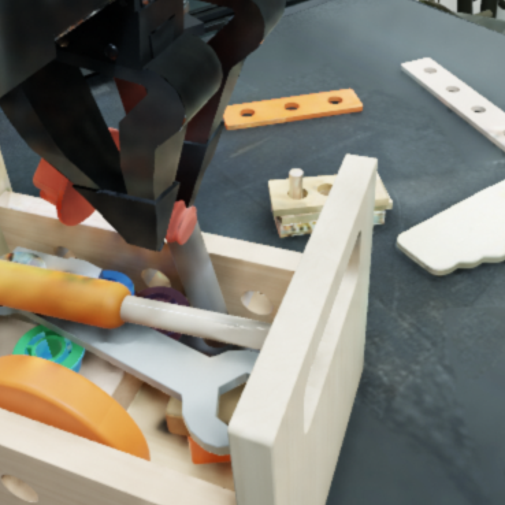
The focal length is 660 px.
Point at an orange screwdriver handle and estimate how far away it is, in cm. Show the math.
Location: (33, 289)
Endpoints: (107, 328), (117, 282)
Apparent span = √((117 − 107)² + (328 − 282)²) = 47 px
True span ≈ 1.9 cm
Depth = focal length × true span / apparent span = 660 × 1.9 / 47 = 26.7 cm
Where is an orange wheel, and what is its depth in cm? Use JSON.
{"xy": [39, 383], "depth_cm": 22.8}
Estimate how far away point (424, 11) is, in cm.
67.5
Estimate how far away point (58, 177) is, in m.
0.203
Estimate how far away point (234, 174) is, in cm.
46.8
